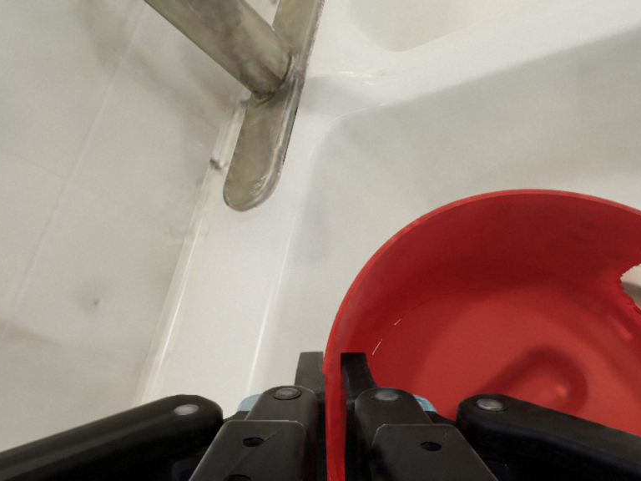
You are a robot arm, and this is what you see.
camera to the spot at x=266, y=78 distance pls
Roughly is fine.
38cm.
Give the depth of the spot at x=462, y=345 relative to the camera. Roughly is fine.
17cm.
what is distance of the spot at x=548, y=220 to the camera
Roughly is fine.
14cm.
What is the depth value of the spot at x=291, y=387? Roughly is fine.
9cm.
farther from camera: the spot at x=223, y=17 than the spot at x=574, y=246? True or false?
True.
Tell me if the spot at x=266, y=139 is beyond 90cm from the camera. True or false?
False.
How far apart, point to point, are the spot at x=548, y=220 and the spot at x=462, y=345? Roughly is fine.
5cm.
